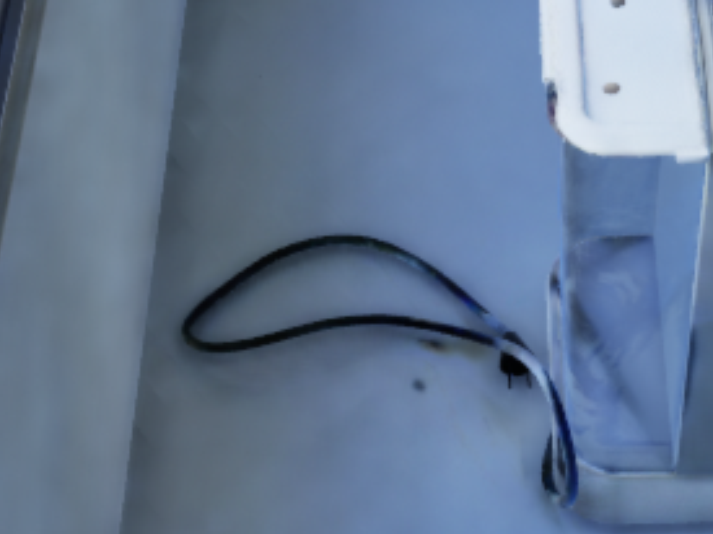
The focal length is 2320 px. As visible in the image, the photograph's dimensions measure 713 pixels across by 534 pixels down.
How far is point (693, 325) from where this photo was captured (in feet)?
3.834

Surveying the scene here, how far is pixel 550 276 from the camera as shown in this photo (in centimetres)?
136.8

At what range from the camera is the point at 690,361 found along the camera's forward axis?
1.188m

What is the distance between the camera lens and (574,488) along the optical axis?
4.075ft

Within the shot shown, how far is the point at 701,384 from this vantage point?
3.941 ft

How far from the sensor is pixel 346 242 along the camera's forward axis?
1440 millimetres

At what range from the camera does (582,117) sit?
1098 mm

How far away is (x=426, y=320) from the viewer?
1.373 meters

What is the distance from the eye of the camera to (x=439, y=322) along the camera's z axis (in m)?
1.366
